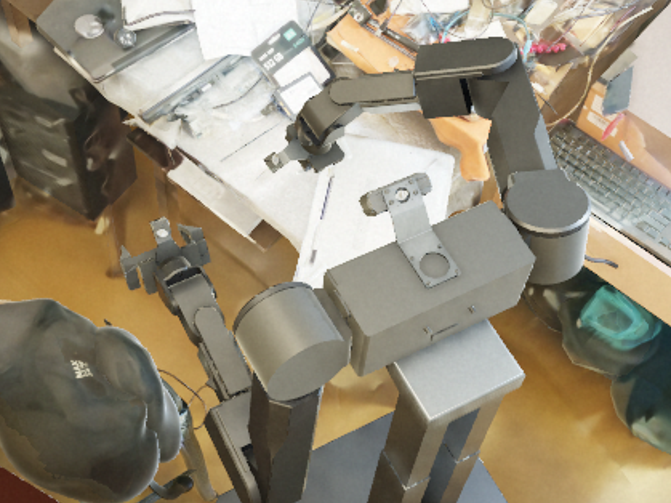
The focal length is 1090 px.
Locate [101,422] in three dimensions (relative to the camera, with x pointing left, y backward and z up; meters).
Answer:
(0.393, -1.856, -0.287)

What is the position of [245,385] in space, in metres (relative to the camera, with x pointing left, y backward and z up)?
(0.139, -1.703, -0.208)

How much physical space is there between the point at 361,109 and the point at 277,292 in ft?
1.940

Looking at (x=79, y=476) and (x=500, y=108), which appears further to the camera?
(x=79, y=476)

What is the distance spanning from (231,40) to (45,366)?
2.450 ft

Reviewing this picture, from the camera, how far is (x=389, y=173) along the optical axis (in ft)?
6.924

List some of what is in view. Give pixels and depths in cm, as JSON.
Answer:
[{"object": "grey keyboard", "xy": [612, 189], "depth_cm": 210.7}, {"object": "black backpack", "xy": [40, 366], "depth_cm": 185.2}]

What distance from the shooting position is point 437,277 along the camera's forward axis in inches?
55.62

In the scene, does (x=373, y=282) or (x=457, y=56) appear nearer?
(x=373, y=282)

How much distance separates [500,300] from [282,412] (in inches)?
13.08

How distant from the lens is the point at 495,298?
4.836 feet

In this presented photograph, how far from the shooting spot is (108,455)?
1.865m

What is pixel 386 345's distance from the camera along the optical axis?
1.411 m

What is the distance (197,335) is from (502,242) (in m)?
0.542

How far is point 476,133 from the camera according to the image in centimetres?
206.5

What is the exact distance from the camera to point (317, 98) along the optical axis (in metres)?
1.874

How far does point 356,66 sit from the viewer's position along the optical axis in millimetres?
2273

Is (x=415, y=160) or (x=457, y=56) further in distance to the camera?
(x=415, y=160)
